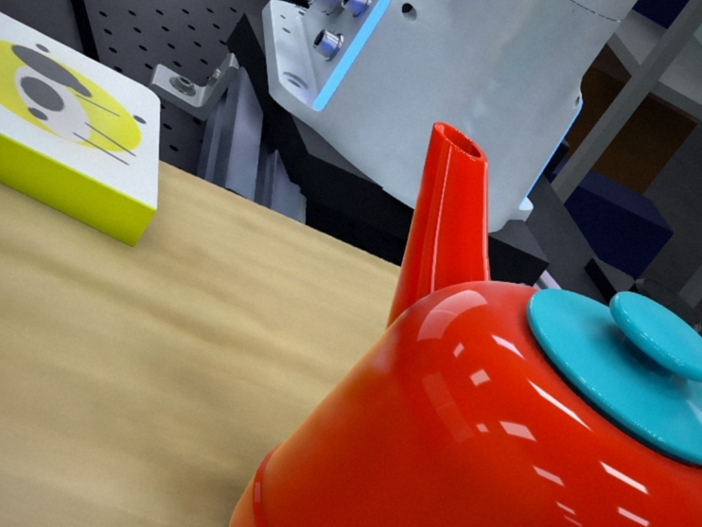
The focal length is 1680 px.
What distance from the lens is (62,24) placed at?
3.484 feet

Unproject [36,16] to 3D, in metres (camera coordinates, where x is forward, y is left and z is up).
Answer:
(1.047, 0.196, 0.154)

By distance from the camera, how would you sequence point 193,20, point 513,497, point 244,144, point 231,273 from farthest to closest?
point 193,20
point 244,144
point 231,273
point 513,497

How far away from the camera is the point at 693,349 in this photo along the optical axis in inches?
14.13

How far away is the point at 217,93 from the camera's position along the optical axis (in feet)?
3.343

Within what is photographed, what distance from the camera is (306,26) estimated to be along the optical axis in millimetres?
1035

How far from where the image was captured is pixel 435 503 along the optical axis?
336mm

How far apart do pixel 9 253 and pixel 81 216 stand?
41 millimetres

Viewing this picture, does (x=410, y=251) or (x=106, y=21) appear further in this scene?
(x=106, y=21)

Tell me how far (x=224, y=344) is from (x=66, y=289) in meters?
0.050

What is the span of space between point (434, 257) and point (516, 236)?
0.576 m

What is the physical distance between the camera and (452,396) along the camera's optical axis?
0.340 metres

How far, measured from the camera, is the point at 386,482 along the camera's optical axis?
34.3 centimetres

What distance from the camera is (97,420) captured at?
1.324 feet

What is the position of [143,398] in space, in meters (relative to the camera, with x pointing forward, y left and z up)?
(0.424, 0.052, -0.034)

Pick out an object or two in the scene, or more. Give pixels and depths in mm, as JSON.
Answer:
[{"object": "white book", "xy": [88, 129], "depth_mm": 505}]

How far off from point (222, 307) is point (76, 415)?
0.324 feet

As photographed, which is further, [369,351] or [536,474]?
[369,351]
